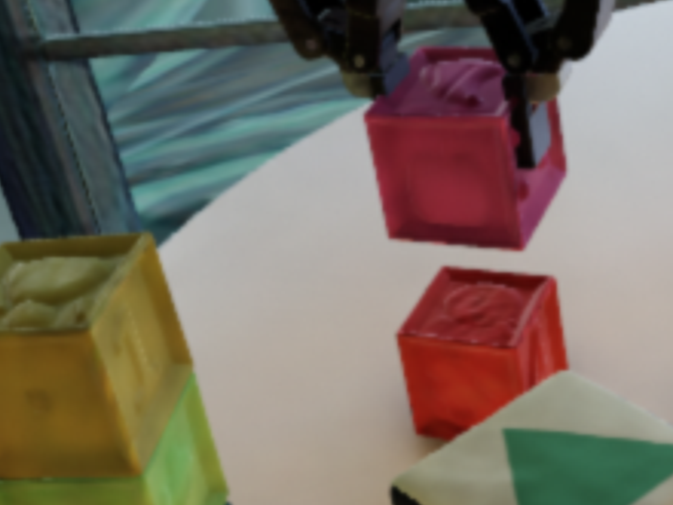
I'm trying to tell which is farther from the camera, the yellow cube seen at column 56, row 402 or the magenta cube seen at column 466, row 172.
Answer:
The magenta cube.
Can you tell if pixel column 133, row 350 is closer to the camera than pixel column 380, row 482? Yes or no?
Answer:
Yes.
If I drew a straight line from the yellow cube seen at column 56, row 402 to pixel column 386, row 32, how long would it be?
Answer:
About 17.8 centimeters.
Camera-to-pixel column 270, row 448 range?
Answer:
About 53.6 centimeters.
Find the distance between pixel column 386, row 32 and the camera.
Answer:
About 43.6 centimeters.
Give me the range from the camera to pixel column 123, row 500.
Answer:
About 37.1 centimeters.
Please tell me the depth of pixel column 215, row 396 as seen from the camera.
Answer:
About 57.7 centimeters.
Pixel column 457, row 212 is how far from the camera?
Answer:
About 43.2 centimeters.
